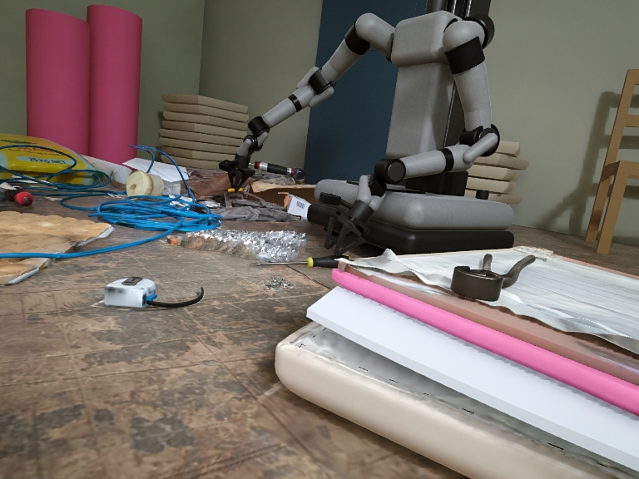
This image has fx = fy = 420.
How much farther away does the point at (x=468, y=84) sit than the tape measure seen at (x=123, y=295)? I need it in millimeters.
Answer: 413 mm
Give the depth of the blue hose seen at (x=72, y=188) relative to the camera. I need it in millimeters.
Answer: 1650 mm
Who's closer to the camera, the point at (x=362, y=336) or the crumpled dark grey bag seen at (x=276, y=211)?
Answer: the point at (x=362, y=336)
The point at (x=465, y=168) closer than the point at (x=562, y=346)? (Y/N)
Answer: N
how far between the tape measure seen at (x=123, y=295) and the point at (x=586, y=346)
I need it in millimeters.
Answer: 615 mm
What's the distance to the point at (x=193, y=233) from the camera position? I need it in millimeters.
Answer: 1097 mm
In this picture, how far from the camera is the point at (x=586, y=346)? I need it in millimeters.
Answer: 348 mm
